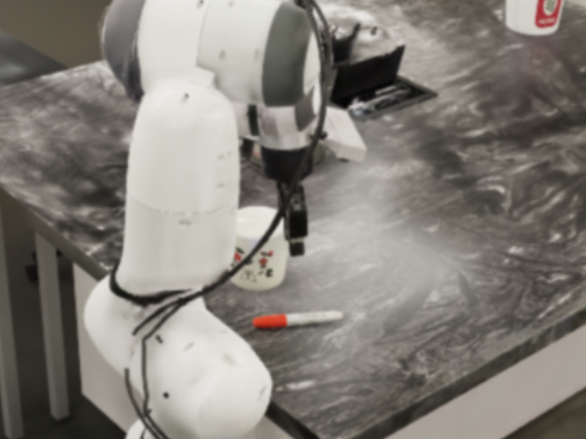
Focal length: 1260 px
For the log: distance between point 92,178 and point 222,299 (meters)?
0.46 m.

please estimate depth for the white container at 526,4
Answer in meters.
2.95 m.

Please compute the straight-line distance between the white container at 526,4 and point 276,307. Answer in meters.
1.31 m.

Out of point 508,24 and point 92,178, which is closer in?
Point 92,178.

